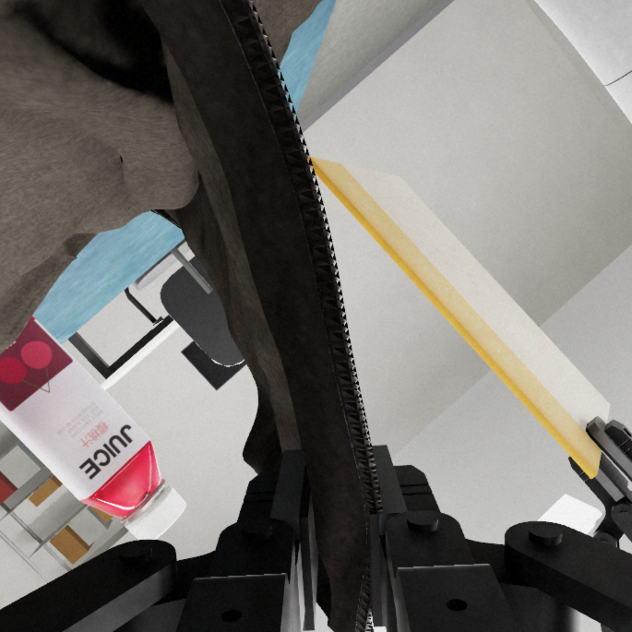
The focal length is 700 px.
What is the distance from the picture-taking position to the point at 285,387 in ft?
0.54

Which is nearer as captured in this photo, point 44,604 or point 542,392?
point 44,604

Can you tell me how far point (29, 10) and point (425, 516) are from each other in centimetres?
9.3

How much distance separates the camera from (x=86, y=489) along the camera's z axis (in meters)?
0.45

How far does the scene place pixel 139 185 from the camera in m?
0.29

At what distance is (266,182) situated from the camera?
9.3 cm

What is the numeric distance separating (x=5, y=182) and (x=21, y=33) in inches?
5.37

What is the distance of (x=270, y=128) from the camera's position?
0.09 metres

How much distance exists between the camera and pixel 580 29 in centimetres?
46.1

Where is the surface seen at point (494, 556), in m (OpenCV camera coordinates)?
(0.029, 0.039, 0.109)

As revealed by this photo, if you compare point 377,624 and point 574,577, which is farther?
point 377,624

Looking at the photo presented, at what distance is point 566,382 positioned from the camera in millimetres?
403

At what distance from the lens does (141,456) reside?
0.47 meters

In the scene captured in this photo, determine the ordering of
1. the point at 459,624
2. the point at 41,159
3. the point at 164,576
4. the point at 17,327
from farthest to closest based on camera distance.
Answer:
1. the point at 17,327
2. the point at 41,159
3. the point at 164,576
4. the point at 459,624

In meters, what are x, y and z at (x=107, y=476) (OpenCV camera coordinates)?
(-0.136, 0.105, 0.454)

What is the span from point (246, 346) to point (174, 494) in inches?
9.14

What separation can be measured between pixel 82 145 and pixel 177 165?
52mm

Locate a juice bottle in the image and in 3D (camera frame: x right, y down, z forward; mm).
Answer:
(128,484), at (-124, 112, 461)
